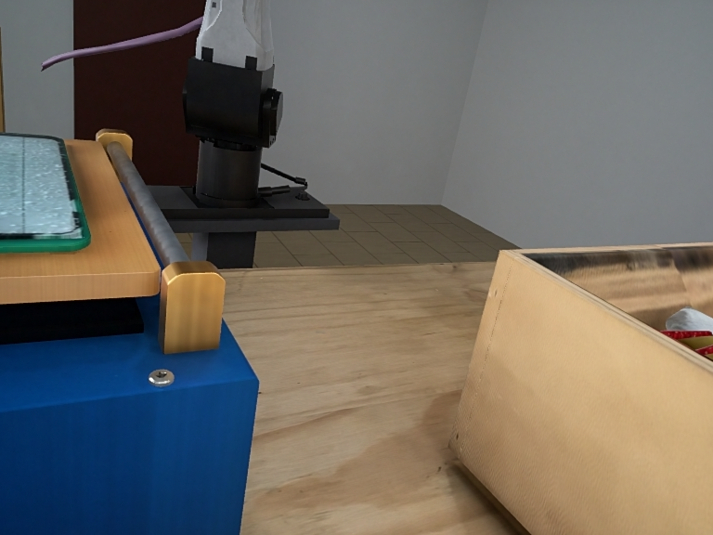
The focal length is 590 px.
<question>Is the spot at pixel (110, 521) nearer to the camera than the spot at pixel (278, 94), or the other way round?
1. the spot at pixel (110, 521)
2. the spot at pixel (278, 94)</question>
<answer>1.</answer>
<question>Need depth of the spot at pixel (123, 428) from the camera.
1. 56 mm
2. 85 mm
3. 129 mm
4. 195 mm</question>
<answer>4.</answer>
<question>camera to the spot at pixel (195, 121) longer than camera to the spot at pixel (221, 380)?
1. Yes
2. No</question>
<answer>1.</answer>
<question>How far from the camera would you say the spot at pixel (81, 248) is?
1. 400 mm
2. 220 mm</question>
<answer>2.</answer>
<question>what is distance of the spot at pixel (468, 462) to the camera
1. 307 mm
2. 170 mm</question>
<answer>1.</answer>
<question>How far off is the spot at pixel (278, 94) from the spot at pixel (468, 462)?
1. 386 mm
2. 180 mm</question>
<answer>1.</answer>
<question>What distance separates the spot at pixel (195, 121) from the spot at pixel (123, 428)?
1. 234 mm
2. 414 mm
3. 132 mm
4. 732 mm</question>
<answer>2.</answer>
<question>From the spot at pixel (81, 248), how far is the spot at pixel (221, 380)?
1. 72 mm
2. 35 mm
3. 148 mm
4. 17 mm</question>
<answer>1.</answer>
